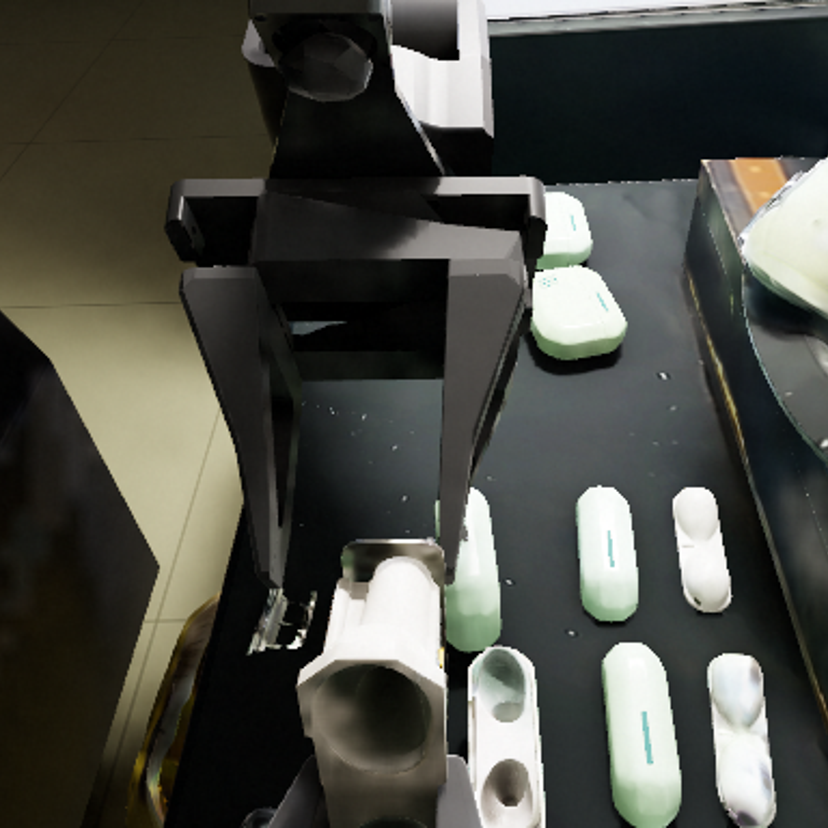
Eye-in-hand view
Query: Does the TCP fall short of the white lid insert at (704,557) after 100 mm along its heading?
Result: yes
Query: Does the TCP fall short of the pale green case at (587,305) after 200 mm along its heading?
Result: yes
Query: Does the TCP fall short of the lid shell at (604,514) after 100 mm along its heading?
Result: yes
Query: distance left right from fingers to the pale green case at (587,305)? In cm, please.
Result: 7 cm to the right
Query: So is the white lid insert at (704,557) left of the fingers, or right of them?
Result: right
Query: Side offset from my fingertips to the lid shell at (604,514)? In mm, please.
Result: 64 mm to the right
